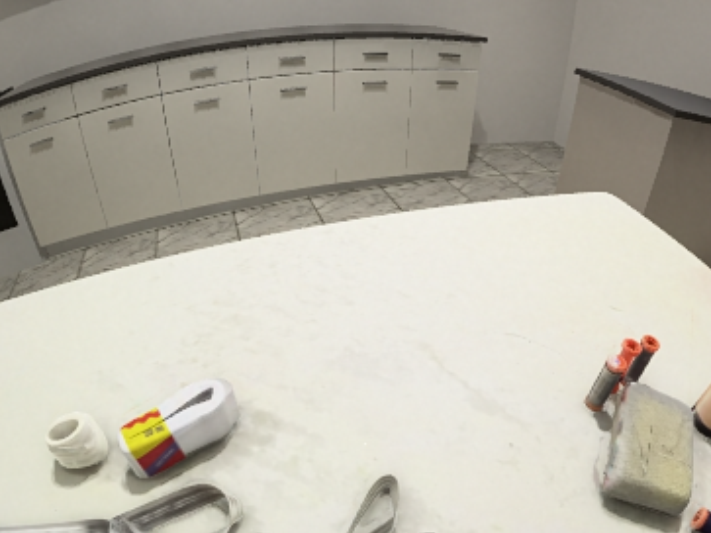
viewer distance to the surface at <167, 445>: 30 centimetres.
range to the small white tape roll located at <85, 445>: 29 centimetres.
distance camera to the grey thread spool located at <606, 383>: 34 centimetres.
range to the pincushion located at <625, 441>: 29 centimetres.
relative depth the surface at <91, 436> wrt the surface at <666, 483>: 5 centimetres.
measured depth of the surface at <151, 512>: 27 centimetres.
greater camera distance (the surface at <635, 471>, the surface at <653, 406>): The surface at <653, 406>.
